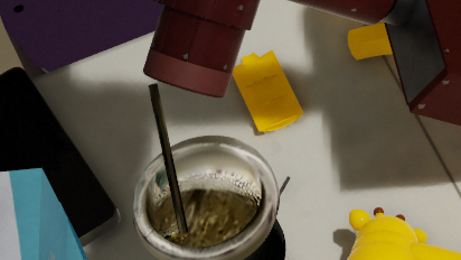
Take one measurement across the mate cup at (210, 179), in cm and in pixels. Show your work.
True span ≈ 9.1 cm
Opposite edges: (139, 179), (277, 179)
Span in pixels = 277 − 139 = 138 px
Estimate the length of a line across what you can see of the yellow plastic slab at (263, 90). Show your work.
True span ≈ 3.6 cm
Opposite edges: (245, 100), (287, 79)
Span in pixels = √((287 − 245)² + (100 − 79)²) = 47 px
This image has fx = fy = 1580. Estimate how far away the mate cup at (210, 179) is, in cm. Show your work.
Distance from the camera = focal length × true span ÷ span in pixels = 1580 × 9.1 ÷ 138 = 104.2 cm
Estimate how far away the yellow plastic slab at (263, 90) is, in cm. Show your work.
Distance from the camera = focal length × true span ÷ span in pixels = 1580 × 3.6 ÷ 47 = 121.0 cm
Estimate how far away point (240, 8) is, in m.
0.964
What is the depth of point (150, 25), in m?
1.796
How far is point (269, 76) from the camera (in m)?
1.204
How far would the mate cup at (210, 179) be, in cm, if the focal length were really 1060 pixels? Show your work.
Distance from the camera = focal length × true span ÷ span in pixels = 1060 × 9.1 ÷ 138 = 69.9 cm
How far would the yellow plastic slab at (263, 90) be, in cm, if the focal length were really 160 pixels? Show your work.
Distance from the camera = focal length × true span ÷ span in pixels = 160 × 3.6 ÷ 47 = 12.3 cm
